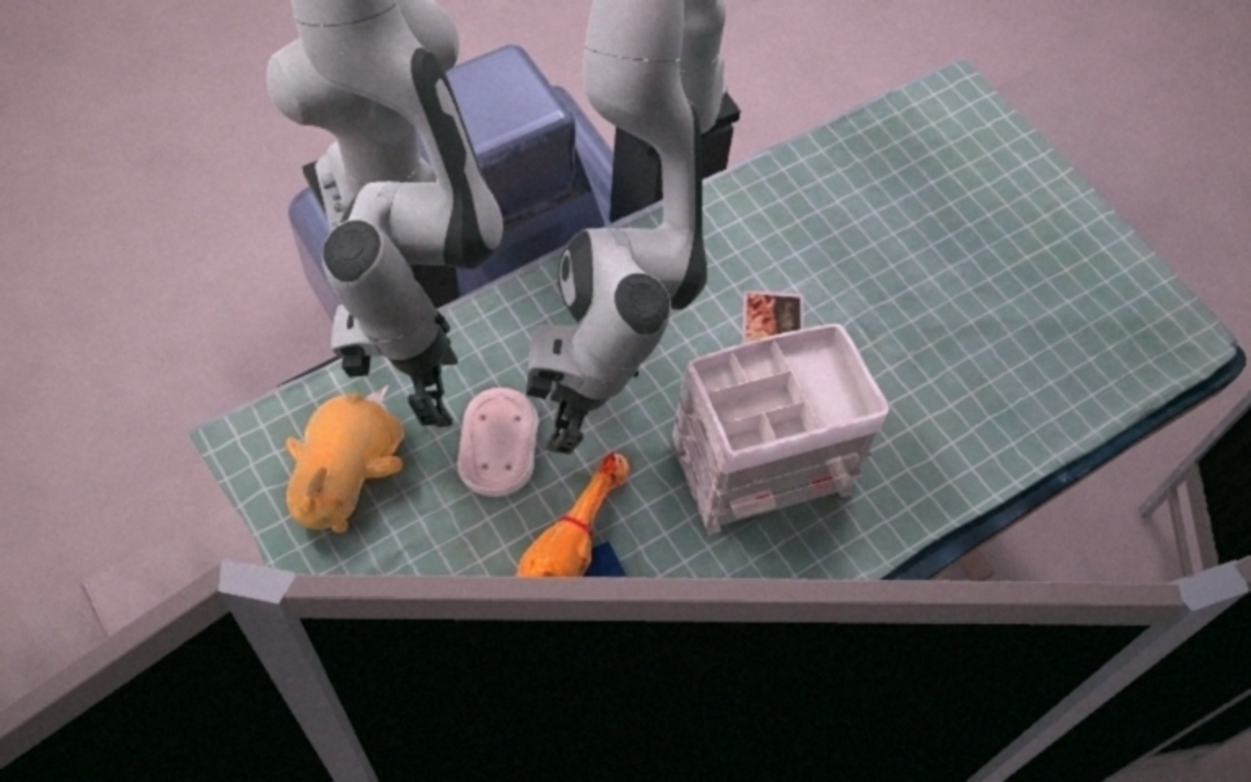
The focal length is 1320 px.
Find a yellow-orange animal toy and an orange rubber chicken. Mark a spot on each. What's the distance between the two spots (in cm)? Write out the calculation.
Yellow-orange animal toy: pixel (352, 443), depth ≈ 172.6 cm
Orange rubber chicken: pixel (544, 559), depth ≈ 165.8 cm
Gap in the image plane ≈ 29.2 cm
Depth gap = 172.6 - 165.8 = 6.8 cm
Total distance = √(gap in the image plane² + depth gap²) = √(29.2² + 6.8²) = 30.0 cm
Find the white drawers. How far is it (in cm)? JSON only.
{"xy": [818, 395], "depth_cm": 169.4}
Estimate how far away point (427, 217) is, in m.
1.505
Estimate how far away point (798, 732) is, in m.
0.922
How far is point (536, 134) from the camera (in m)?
2.091
